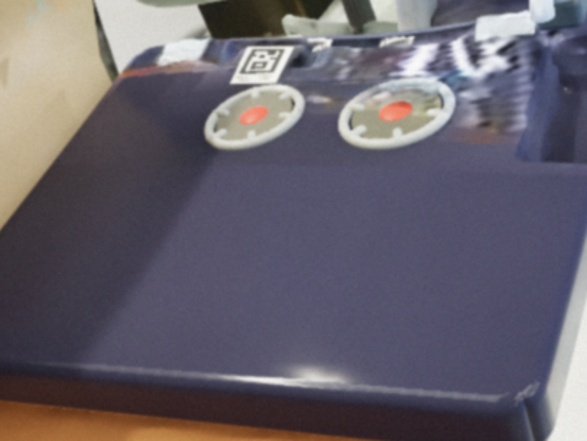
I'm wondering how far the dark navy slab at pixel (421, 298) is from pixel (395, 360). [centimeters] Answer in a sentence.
The dark navy slab at pixel (421, 298) lies at a distance from pixel (395, 360) of about 5.0 cm.
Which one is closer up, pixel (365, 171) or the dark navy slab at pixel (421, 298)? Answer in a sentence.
For pixel (365, 171) versus the dark navy slab at pixel (421, 298), closer to the camera is the dark navy slab at pixel (421, 298).
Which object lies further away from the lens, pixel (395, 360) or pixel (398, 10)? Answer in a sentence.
Comparing pixel (395, 360) with pixel (398, 10), the object at greater depth is pixel (398, 10).
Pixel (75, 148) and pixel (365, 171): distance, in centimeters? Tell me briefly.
Pixel (75, 148) and pixel (365, 171) are 29.7 cm apart.
